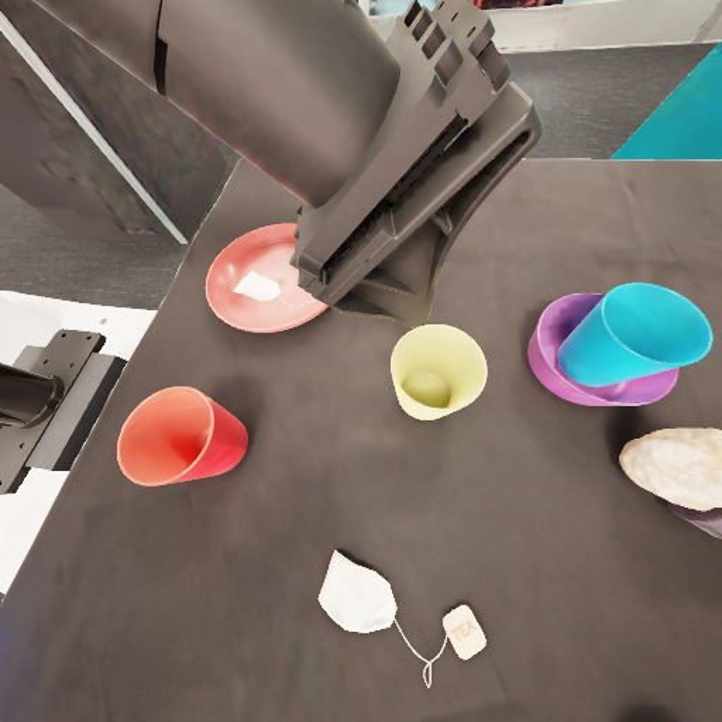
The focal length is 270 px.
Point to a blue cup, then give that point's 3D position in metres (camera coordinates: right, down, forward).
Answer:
(643, 312), at (0.257, -0.044, 0.245)

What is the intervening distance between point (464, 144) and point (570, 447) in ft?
0.94

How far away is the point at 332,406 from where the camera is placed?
297 mm

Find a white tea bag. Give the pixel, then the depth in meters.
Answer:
(360, 587), 0.223 meters

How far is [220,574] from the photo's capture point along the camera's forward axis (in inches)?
9.51

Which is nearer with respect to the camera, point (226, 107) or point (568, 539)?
point (226, 107)

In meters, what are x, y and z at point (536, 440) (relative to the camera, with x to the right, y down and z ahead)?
(0.174, 0.079, 0.267)

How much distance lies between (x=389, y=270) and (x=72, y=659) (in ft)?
1.32

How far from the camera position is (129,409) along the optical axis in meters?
0.31

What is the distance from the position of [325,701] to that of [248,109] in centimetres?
35.4

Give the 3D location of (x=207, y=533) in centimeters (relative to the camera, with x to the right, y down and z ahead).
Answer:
(-14.5, 16.4, 25.6)

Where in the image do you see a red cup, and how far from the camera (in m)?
(171, 449), 0.254 m

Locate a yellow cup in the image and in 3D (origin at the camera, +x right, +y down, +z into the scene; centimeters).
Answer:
[442,353], at (7.9, -0.8, 26.2)

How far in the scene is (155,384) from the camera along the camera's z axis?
325 millimetres

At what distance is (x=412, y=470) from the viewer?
0.27 m

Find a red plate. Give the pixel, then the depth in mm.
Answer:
(264, 246), 400 mm

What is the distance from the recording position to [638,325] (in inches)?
10.02

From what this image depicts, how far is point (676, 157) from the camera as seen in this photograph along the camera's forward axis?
0.66 meters

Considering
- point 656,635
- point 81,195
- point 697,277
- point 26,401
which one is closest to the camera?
point 656,635

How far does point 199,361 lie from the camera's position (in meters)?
0.33

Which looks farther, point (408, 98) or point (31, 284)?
point (31, 284)

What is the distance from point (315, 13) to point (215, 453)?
0.24m
